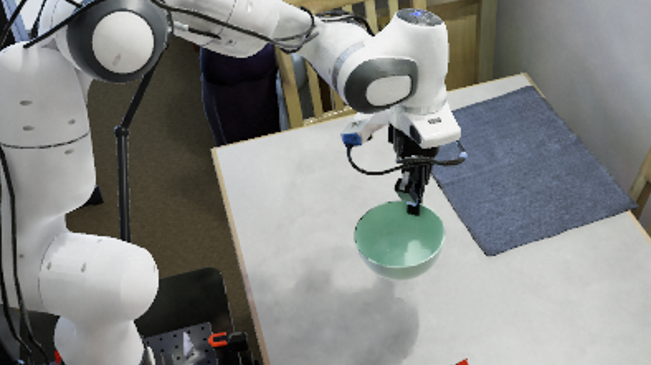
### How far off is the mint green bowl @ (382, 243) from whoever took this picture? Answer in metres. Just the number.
1.40

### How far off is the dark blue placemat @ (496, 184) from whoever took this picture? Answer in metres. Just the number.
1.65

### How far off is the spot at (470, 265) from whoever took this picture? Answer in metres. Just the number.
1.51

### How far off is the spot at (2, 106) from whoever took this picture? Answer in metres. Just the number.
0.95

